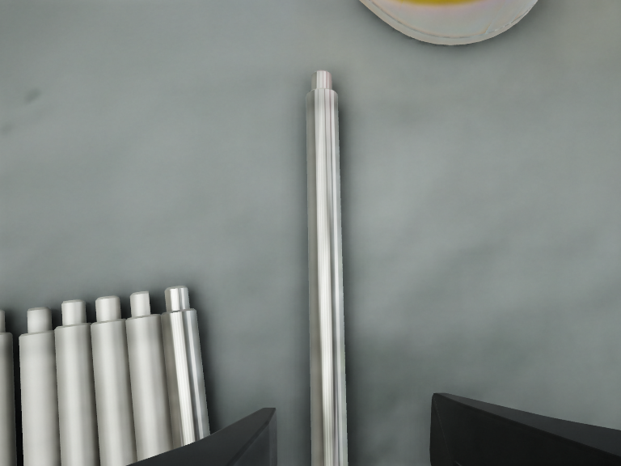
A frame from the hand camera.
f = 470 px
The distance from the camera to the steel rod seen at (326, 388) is 10 centimeters.
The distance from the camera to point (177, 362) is 10 centimeters.
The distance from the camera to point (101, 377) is 10 centimeters.
